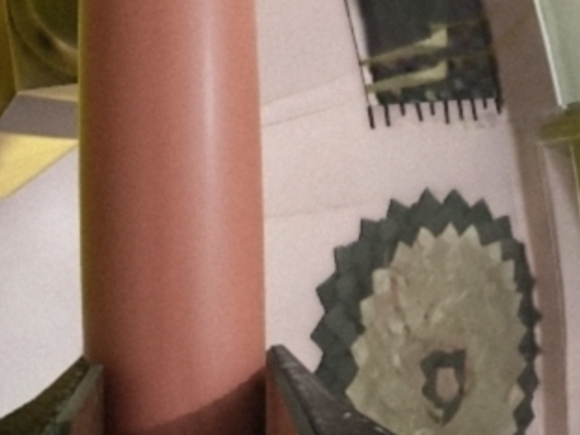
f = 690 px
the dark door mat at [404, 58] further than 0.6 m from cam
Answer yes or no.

yes

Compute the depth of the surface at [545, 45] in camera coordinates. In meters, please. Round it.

1.3 m

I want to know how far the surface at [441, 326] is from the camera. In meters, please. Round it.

1.3 m

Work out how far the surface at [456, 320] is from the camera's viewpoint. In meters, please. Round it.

1.3 m

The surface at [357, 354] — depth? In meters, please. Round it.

1.2 m

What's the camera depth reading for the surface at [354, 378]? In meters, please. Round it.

1.2 m

